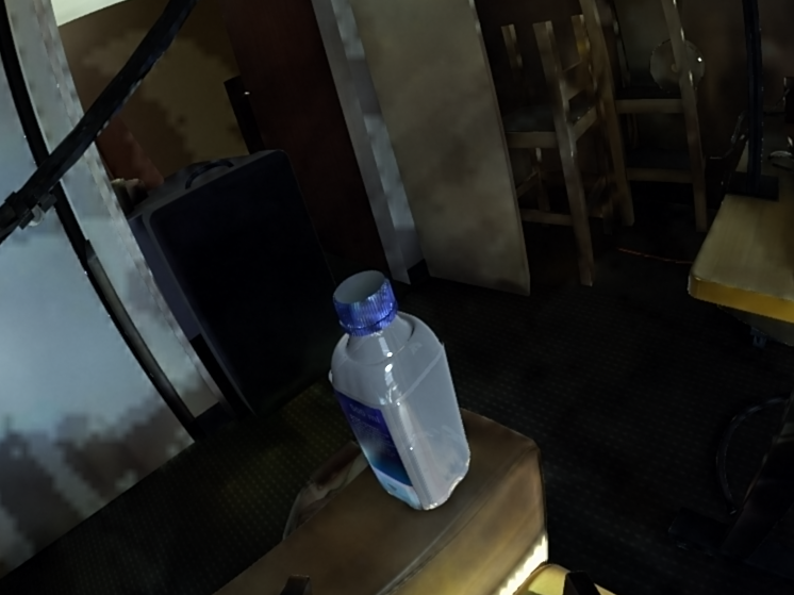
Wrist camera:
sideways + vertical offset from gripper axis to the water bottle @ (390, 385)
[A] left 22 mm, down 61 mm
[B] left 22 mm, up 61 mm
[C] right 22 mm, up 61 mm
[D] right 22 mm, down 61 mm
[B]
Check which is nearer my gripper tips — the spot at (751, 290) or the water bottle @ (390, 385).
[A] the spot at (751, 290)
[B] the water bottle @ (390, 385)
[B]
